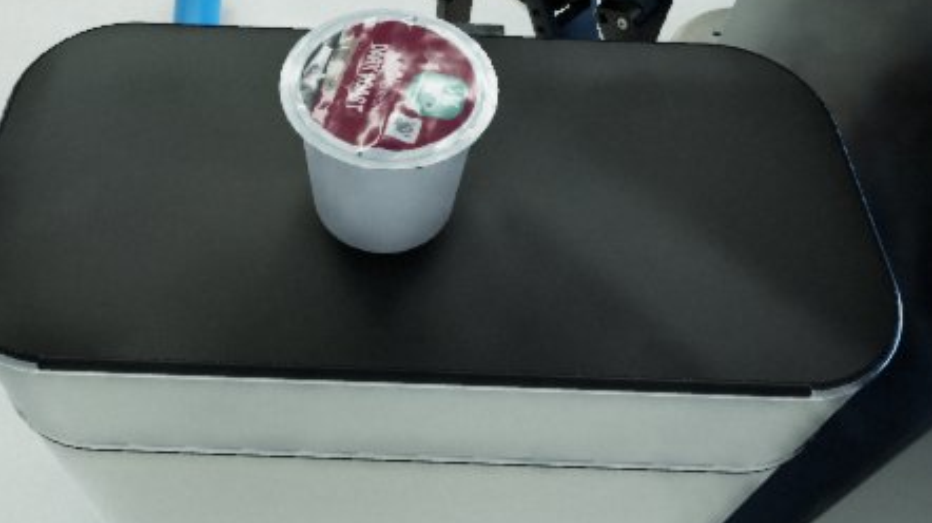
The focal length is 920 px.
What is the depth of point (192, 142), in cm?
25.6
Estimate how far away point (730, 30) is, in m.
0.41
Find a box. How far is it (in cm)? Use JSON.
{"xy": [564, 353], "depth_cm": 21.9}
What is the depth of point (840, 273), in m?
0.23
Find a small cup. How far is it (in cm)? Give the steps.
Pixel: (389, 83)
Opposite edges: (362, 10), (435, 233)
Size in pixels = √((435 - 362)² + (233 - 10)²) = 235 px
True size ≈ 5.9 cm
Depth = focal length · true size / size in pixels = 920 · 5.9 / 235 = 23.1 cm
